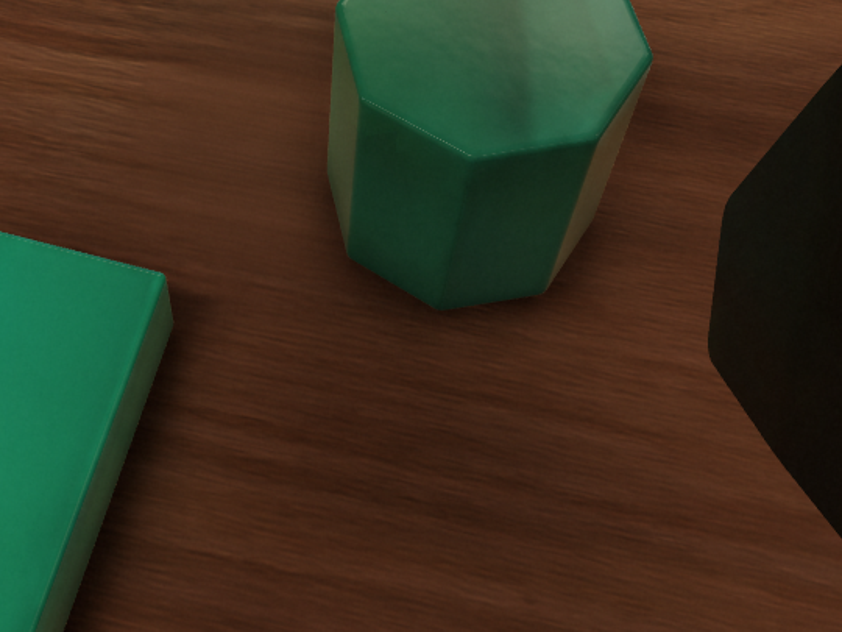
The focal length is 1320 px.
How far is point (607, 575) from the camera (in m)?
0.170
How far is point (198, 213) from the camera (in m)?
0.200
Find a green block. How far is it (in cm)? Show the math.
Pixel: (507, 56)
Edges: (332, 59), (612, 165)
Apparent size = √((612 − 332)² + (165 − 59)²) = 299 px
Real size ≈ 4.0 cm
Depth = focal length × real size / apparent size = 1320 × 4.0 / 299 = 17.7 cm
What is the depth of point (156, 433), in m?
0.181
